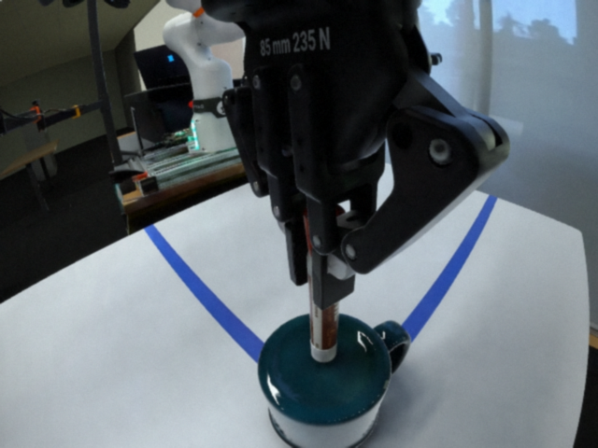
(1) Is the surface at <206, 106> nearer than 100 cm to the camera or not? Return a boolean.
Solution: True
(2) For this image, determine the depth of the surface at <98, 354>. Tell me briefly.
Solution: It's about 27.3 cm away.
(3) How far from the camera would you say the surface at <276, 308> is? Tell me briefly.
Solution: 34.7 cm from the camera.
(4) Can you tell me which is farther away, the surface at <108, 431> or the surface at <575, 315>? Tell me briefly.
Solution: The surface at <575, 315>, I'd say.
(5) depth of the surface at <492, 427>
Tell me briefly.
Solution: That's 17.8 cm.
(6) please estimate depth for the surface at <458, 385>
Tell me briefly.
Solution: It's 22.7 cm away.
